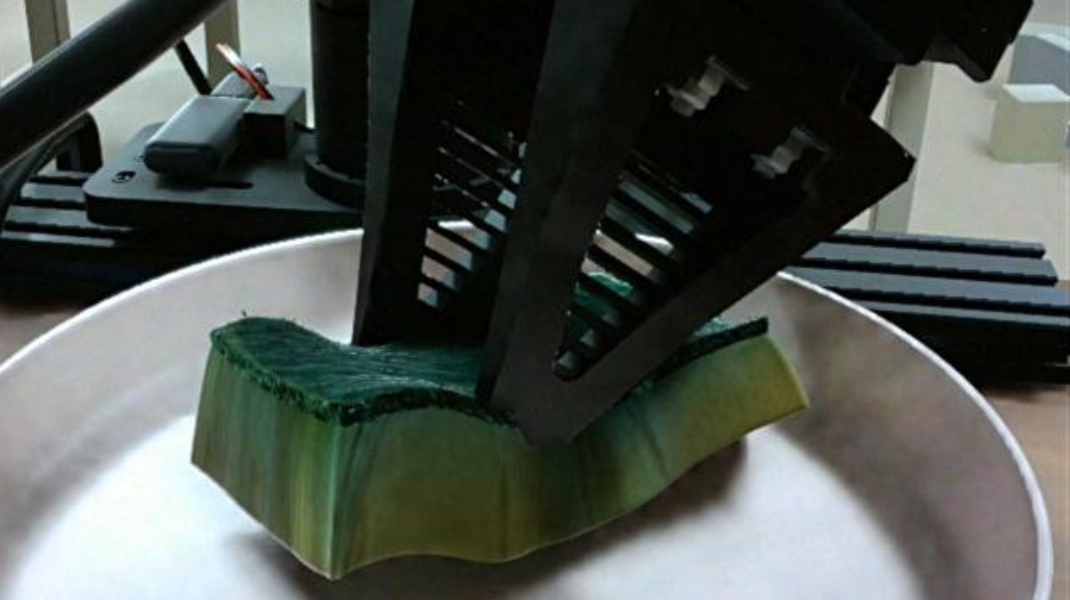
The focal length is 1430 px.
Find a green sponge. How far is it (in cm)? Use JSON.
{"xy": [306, 453], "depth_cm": 21.7}
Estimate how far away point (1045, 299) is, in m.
0.420
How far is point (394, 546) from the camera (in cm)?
21.7
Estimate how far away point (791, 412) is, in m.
0.253
